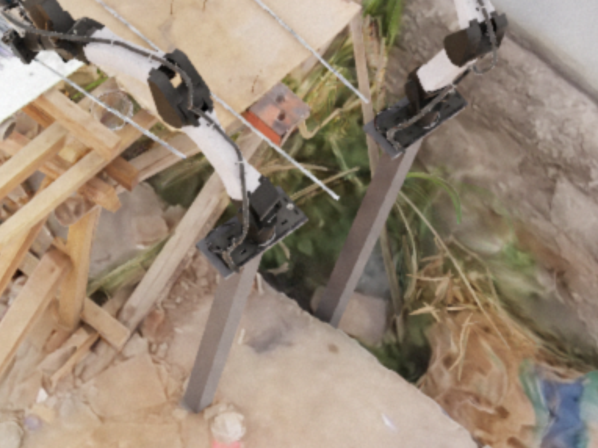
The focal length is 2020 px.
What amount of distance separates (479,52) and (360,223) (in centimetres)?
90.3

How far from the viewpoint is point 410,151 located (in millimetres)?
4387

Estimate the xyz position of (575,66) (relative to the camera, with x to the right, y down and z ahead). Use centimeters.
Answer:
(68.9, -39.2, 502.9)

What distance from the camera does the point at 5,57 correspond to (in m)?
4.19

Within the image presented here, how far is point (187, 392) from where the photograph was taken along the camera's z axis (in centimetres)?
493.3

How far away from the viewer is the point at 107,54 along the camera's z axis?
3893mm

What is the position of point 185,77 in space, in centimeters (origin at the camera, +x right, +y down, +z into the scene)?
(-21.4, -27.6, 379.6)

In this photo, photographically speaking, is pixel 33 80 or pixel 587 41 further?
pixel 587 41

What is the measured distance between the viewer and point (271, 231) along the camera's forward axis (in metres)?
4.05

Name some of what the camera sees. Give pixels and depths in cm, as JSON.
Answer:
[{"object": "rusty block", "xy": [274, 107], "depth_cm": 423.8}, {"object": "white board", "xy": [21, 86], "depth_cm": 417.2}]

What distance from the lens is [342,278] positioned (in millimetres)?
4998

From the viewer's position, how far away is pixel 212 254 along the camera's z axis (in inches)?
160.17

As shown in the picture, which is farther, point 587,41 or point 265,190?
point 587,41

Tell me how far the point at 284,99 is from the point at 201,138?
39.6 cm

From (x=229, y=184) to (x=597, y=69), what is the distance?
1.37m

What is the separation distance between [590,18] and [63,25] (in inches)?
57.82

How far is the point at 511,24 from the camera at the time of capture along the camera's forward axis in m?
5.08
